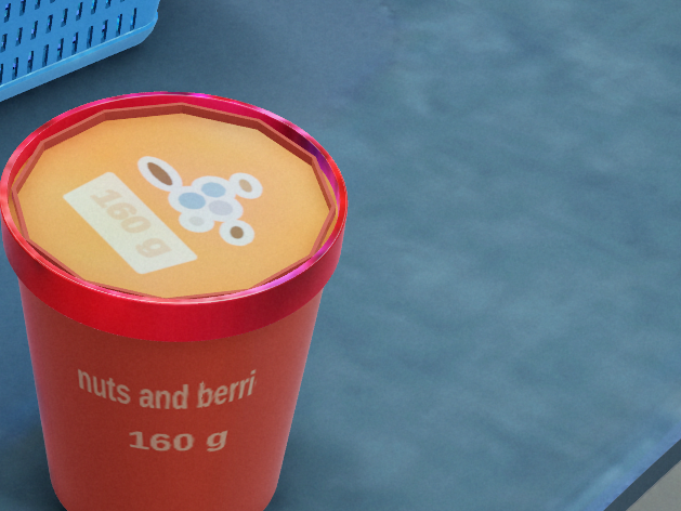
pixel (350, 174) depth value (m) ... 1.208
pixel (121, 287) z distance from camera (m) ... 0.954
range delta pixel (630, 95) minus pixel (332, 502) (m) ... 0.207
depth at pixel (581, 230) (m) ... 1.189
range to pixel (657, 254) (m) ... 1.179
measured depth of pixel (144, 421) (m) ... 0.984
